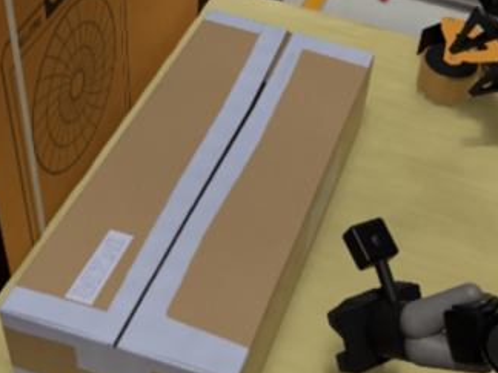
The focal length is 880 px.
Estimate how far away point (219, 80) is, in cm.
121.3
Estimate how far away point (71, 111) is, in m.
1.168
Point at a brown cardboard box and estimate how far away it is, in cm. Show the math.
Position in the image: (232, 246)
Endpoints: (90, 177), (305, 263)
Apparent size = √((305 − 90)² + (263 − 177)²) = 232 px
Real size ≈ 28.4 cm
Depth = focal length × real size ÷ apparent size = 880 × 28.4 ÷ 232 = 107.7 cm
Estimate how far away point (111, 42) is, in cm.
124.8
